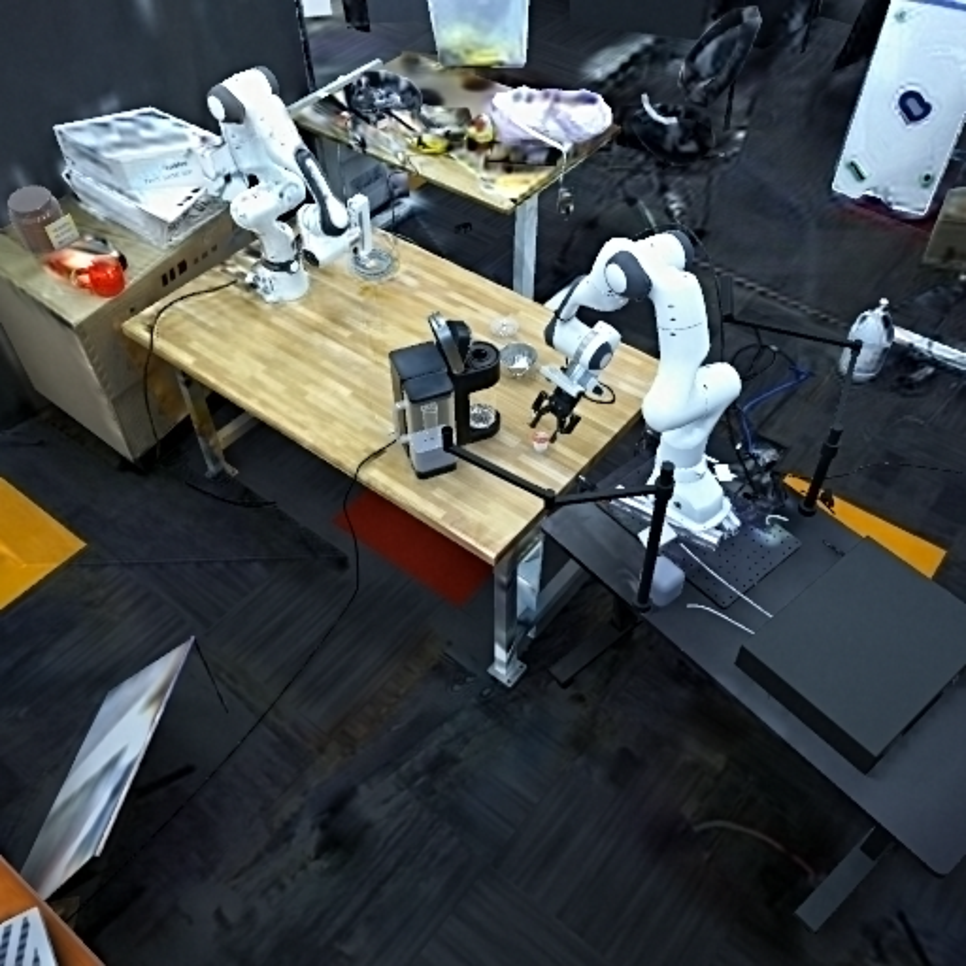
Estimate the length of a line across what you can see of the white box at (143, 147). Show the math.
Real span ≈ 27.5 cm
Edge pixels: (142, 109), (146, 188)
Span in pixels = sqrt((146 - 142)^2 + (188 - 109)^2) = 79 px
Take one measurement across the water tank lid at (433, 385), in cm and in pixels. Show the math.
Real span ≈ 12.0 cm
Edge pixels: (405, 393), (450, 381)
Span in pixels = sqrt((450 - 405)^2 + (393 - 381)^2) = 47 px
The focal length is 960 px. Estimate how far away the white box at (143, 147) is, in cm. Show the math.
Depth = focal length * real span / span in pixels = 960 * 27.5 / 79 = 334.2 cm
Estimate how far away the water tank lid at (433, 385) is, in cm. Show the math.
Depth = focal length * real span / span in pixels = 960 * 12.0 / 47 = 245.1 cm
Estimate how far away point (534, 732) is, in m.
2.928
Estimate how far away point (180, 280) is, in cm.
332.6
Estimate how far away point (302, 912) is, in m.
2.592
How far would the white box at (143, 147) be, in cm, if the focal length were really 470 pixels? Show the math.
Depth = focal length * real span / span in pixels = 470 * 27.5 / 79 = 163.6 cm
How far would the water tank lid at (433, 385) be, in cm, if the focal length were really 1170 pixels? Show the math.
Depth = focal length * real span / span in pixels = 1170 * 12.0 / 47 = 298.7 cm
